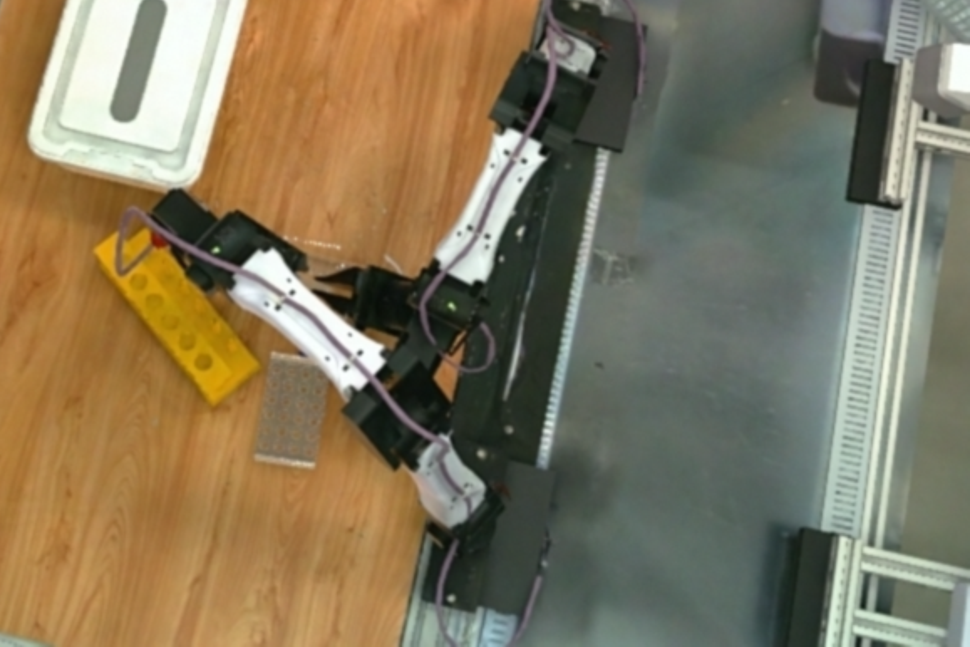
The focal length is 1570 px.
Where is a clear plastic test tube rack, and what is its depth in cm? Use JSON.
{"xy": [305, 366], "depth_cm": 196.4}
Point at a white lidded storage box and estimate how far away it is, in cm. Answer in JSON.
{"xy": [138, 51], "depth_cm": 194.1}
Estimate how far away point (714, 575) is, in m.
1.937
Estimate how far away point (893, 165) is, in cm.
203.3
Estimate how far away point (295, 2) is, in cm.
213.2
